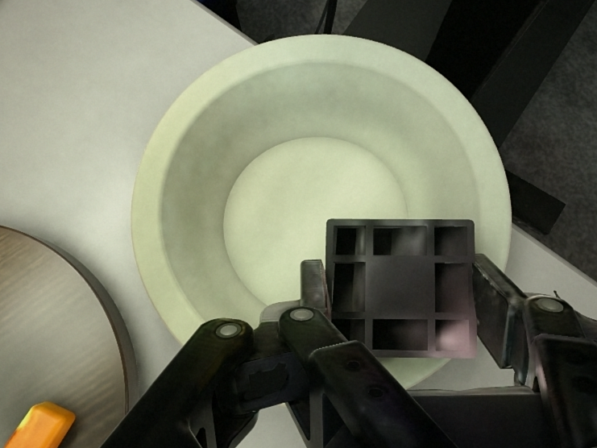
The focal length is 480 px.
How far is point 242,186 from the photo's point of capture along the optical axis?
23.7 centimetres

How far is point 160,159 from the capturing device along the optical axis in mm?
203

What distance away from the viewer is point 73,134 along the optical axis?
0.808 ft

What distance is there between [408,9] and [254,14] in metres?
0.34

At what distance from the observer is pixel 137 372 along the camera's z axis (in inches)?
8.64

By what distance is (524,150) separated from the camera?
100.6 cm

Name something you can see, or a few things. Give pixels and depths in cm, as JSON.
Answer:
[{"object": "small orange block", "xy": [44, 425], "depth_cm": 19.3}]

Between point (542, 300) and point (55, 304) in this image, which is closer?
point (542, 300)

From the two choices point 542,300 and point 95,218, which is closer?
point 542,300

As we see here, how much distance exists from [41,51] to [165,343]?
0.555 ft

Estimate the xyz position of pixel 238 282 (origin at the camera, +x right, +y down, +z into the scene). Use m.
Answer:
(-0.028, 0.027, 0.225)

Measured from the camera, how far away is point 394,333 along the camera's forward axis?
0.17 metres

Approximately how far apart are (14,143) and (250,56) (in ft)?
0.44

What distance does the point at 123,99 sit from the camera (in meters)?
0.25

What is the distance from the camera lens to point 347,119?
23.2 centimetres

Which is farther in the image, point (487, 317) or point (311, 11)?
point (311, 11)

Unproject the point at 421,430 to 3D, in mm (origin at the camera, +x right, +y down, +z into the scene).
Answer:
(20, 33, 77)

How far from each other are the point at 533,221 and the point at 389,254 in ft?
2.77
